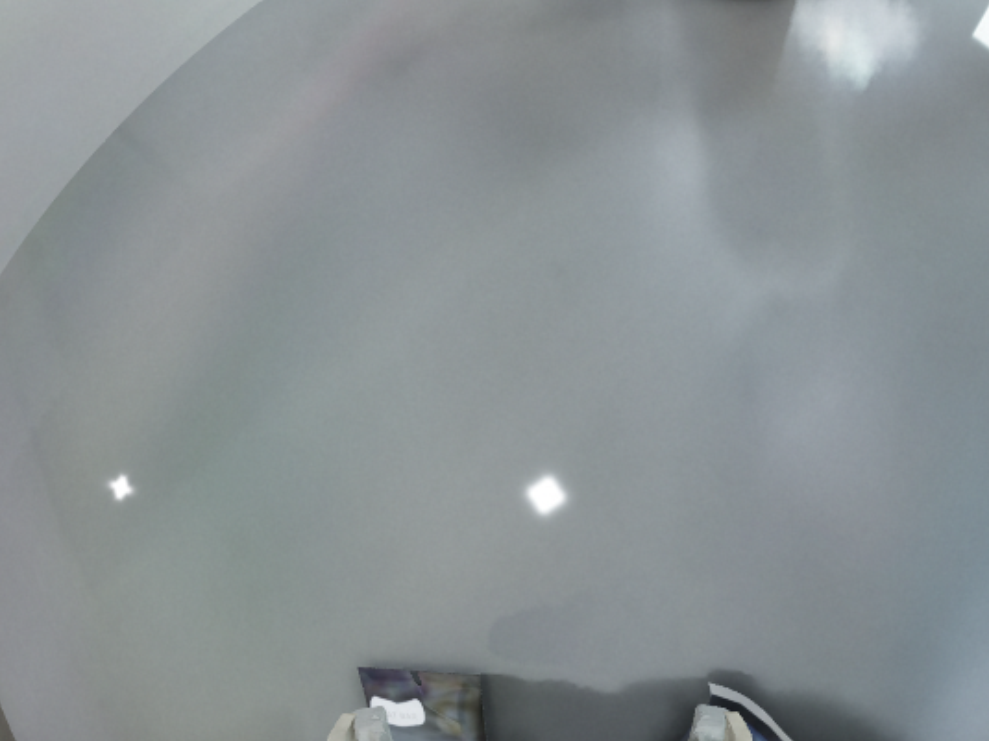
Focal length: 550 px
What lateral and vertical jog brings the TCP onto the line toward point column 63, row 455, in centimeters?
39.2 left / 8.7 up
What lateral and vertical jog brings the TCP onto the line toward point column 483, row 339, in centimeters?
3.3 left / 16.3 up
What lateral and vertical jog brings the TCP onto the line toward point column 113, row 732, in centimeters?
32.2 left / 12.1 down
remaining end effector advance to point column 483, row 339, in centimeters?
10.2
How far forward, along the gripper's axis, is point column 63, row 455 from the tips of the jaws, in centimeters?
13.9
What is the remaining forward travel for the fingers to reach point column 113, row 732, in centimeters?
10.6
